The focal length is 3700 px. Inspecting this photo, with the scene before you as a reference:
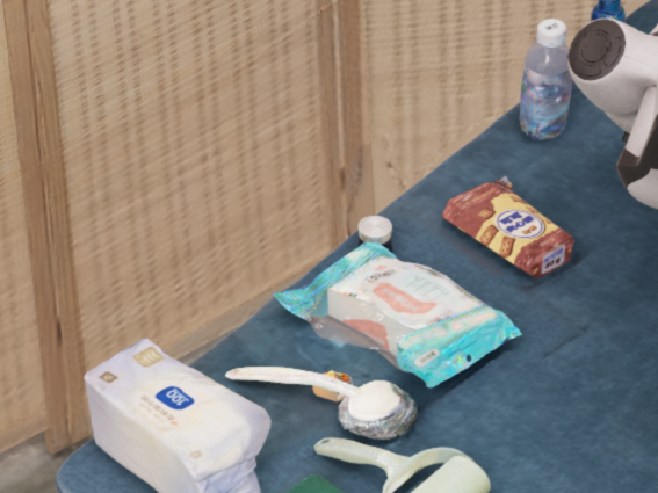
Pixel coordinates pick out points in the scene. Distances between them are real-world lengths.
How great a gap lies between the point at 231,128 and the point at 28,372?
42.6cm

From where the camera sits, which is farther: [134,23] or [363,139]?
[363,139]

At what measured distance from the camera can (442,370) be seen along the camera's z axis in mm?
3954

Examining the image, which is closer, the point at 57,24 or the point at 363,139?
the point at 57,24

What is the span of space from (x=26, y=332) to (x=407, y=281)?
0.979m

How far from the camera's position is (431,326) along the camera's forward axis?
3.980 metres

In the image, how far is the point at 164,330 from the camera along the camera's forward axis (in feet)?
16.659

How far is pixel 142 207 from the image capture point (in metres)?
4.928

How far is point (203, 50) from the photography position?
4.862 metres

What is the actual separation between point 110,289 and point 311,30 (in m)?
0.441

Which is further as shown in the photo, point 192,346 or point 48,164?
point 192,346

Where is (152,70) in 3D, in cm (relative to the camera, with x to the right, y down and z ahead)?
(-22.9, -22.9, 481.4)

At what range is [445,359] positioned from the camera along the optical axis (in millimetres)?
3962

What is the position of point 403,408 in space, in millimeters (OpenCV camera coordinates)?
(79, 173, 3929)

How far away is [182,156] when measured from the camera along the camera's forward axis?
16.183 ft

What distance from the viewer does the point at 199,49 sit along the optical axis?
485.4cm

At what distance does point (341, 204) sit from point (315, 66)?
254mm
